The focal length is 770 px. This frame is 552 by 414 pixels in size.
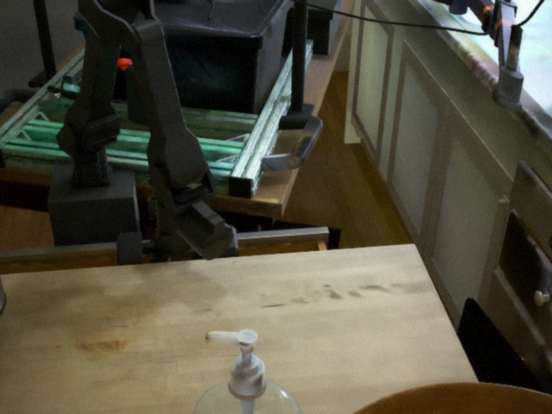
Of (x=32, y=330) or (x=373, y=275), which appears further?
(x=373, y=275)

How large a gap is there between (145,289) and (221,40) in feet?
1.757

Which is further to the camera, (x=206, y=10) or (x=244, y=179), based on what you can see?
(x=206, y=10)

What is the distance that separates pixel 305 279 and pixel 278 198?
0.739ft

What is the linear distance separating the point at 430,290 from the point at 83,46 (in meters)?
1.137

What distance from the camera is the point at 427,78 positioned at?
2.223 m

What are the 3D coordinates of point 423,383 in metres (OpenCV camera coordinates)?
(0.183, 0.220, 0.960)

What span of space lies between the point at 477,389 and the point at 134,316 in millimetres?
590

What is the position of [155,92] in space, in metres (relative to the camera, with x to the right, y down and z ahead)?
(-0.160, -0.152, 1.018)

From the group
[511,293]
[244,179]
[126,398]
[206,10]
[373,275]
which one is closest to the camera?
[126,398]

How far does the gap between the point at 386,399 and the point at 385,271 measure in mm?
590

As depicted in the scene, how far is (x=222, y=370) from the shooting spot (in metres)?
0.972

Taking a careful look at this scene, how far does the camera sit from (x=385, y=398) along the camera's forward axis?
56.1 centimetres

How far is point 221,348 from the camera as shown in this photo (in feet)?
3.298

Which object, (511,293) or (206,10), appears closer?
(206,10)

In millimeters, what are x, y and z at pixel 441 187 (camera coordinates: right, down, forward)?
(466, -55, 2170)

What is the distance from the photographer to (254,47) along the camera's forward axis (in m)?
1.410

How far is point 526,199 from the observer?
5.287 feet

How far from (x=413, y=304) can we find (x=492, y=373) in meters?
0.631

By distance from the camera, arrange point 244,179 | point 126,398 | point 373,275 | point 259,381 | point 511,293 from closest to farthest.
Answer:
1. point 259,381
2. point 126,398
3. point 373,275
4. point 244,179
5. point 511,293

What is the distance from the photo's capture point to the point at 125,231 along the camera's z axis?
129.8 centimetres

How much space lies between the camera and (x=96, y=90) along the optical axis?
3.765 feet

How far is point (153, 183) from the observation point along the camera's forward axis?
106.8cm
